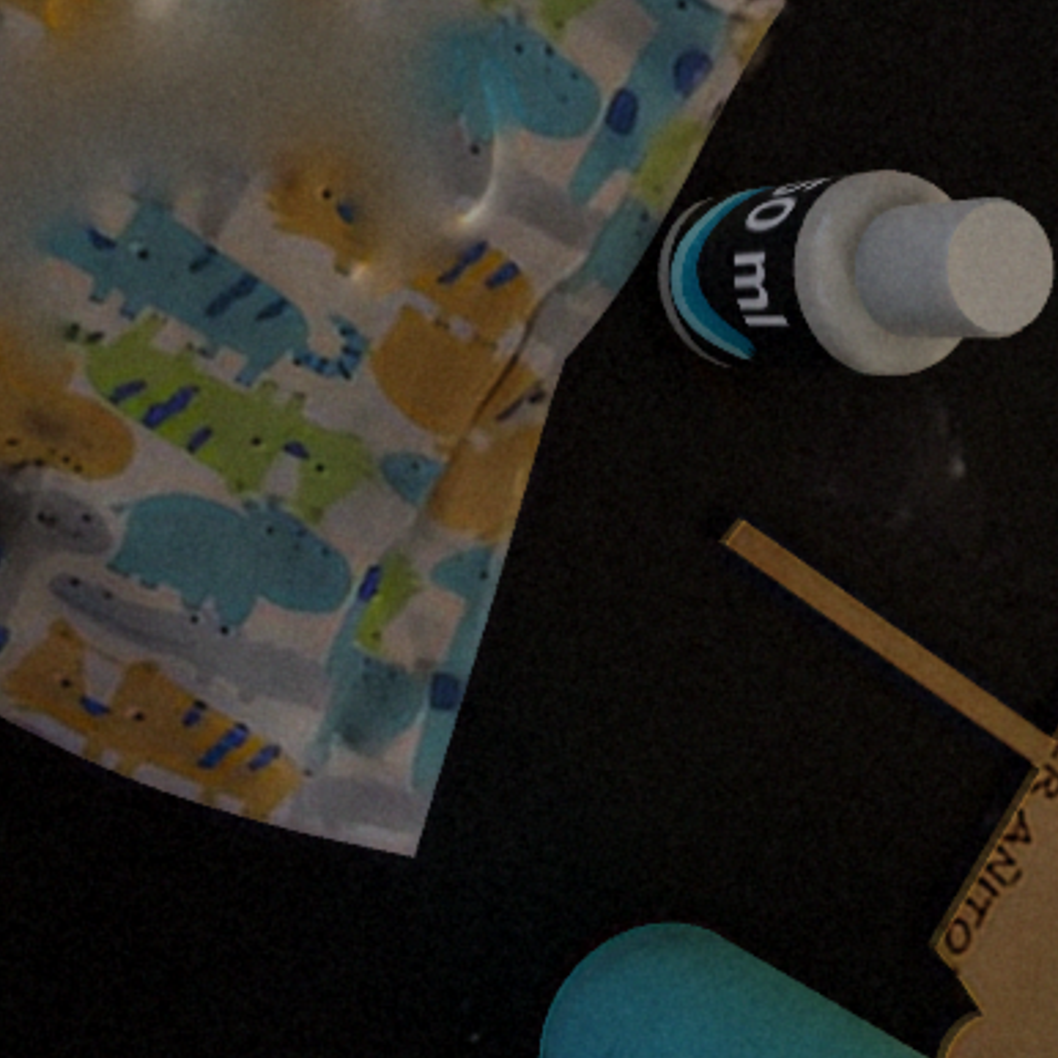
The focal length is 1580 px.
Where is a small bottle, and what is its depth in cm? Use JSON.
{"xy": [746, 289], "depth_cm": 28.7}
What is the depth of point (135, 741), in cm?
30.2
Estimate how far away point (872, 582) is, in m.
0.35
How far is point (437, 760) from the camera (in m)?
0.32
